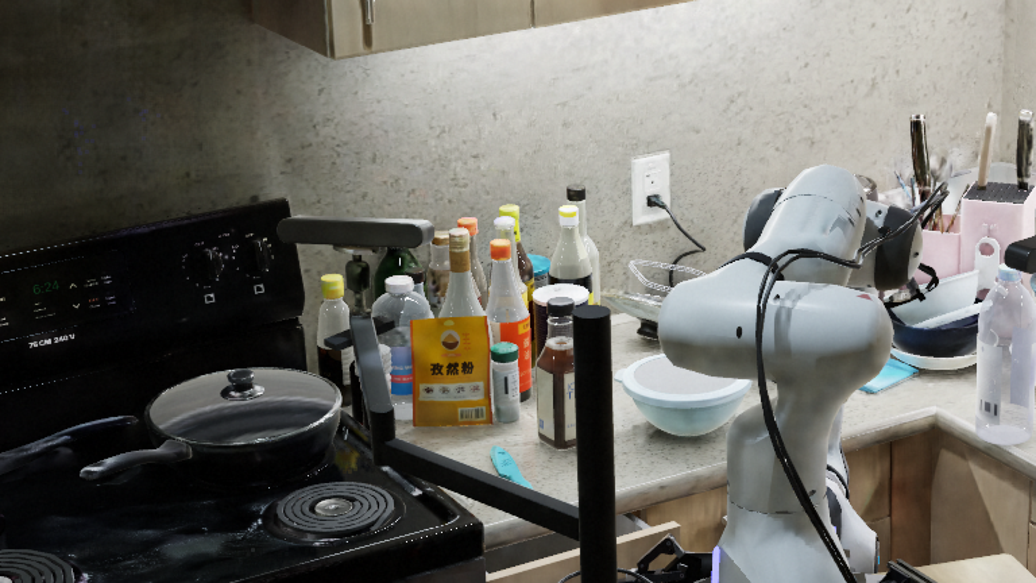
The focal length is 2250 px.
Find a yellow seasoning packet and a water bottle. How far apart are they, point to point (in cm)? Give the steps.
Yellow seasoning packet: pixel (440, 382), depth ≈ 330.3 cm
Water bottle: pixel (997, 317), depth ≈ 312.4 cm
Offset across the image ≈ 78.5 cm
Depth offset = 330.3 - 312.4 = 17.9 cm
Total distance = sqrt(offset across the image^2 + depth offset^2) = sqrt(78.5^2 + 17.9^2) = 80.5 cm
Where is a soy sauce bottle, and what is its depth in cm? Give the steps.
Position in the image: (571, 255)
Edges: (571, 205), (571, 284)
Size in pixels = 284 - 205 = 79 px
Physical size ≈ 12.3 cm
Distance = focal length * physical size / size in pixels = 2250 * 12.3 / 79 = 350.3 cm
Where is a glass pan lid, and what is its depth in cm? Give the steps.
Position in the image: (239, 402)
Edges: (144, 413), (341, 400)
Size in pixels = sqrt((341 - 144)^2 + (413 - 400)^2) = 197 px
Physical size ≈ 26.9 cm
Distance = focal length * physical size / size in pixels = 2250 * 26.9 / 197 = 307.2 cm
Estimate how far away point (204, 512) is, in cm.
297.0
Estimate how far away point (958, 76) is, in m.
3.951
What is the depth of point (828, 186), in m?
2.584
